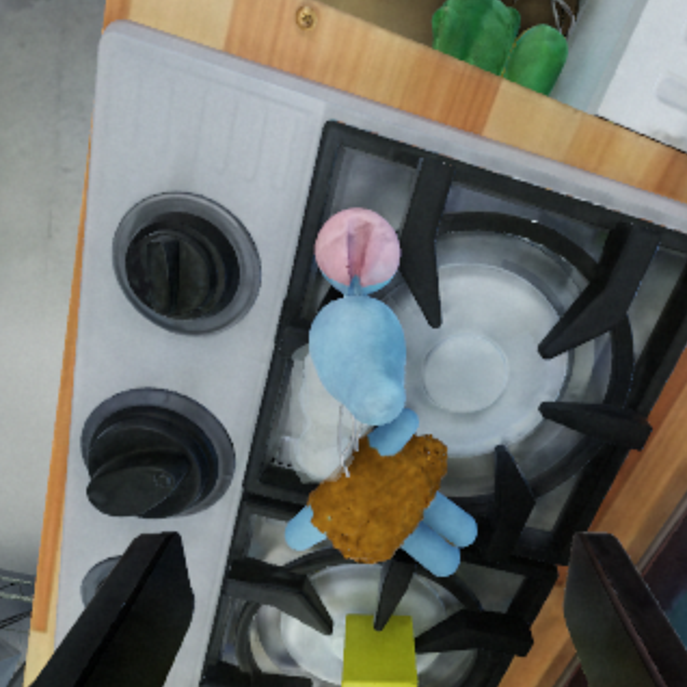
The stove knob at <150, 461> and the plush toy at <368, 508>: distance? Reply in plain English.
Going straight from the stove knob at <150, 461> to the plush toy at <368, 508> covers 8.2 centimetres.

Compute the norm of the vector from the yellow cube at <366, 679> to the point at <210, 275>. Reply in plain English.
The vector from the yellow cube at <366, 679> to the point at <210, 275> has a length of 16.1 centimetres.

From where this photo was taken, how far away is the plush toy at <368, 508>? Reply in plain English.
The z-distance from the camera to the plush toy at <368, 508> is 13.8 centimetres.

